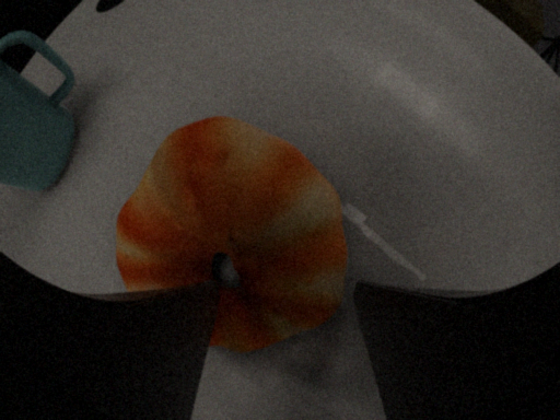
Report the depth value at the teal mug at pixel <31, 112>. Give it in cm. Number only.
10.1
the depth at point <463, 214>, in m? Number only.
0.122
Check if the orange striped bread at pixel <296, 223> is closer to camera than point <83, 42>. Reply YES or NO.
YES
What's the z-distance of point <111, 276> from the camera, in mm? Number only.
132
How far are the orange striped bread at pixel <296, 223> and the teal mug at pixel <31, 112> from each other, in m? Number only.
0.172
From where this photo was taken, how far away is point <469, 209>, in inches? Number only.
4.8
